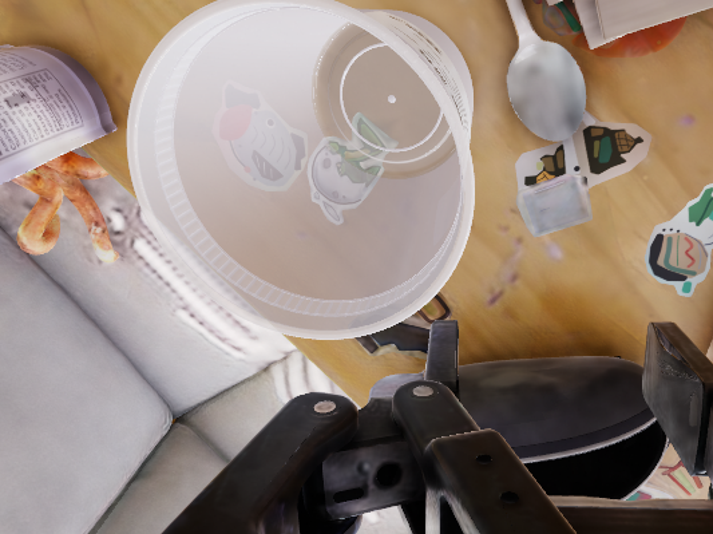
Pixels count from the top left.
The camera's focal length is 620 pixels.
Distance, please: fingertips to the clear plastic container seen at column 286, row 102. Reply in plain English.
Straight-line range from the fingertips to the clear plastic container seen at column 286, row 102: 19.5 centimetres.

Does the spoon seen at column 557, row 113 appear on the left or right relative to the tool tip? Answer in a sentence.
Relative to my fingers, the spoon seen at column 557, row 113 is on my right.

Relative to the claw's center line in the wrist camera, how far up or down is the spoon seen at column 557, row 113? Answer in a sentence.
In the gripper's own frame, the spoon seen at column 557, row 113's up/down displacement from the approach line is 5.2 centimetres up.

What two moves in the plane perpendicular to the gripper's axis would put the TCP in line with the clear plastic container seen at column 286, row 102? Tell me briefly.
Move 10.6 centimetres left and 5.7 centimetres up.

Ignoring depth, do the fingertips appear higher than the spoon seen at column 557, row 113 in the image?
No.

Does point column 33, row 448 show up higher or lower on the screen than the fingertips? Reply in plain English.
In the picture, point column 33, row 448 appears lower than the fingertips.

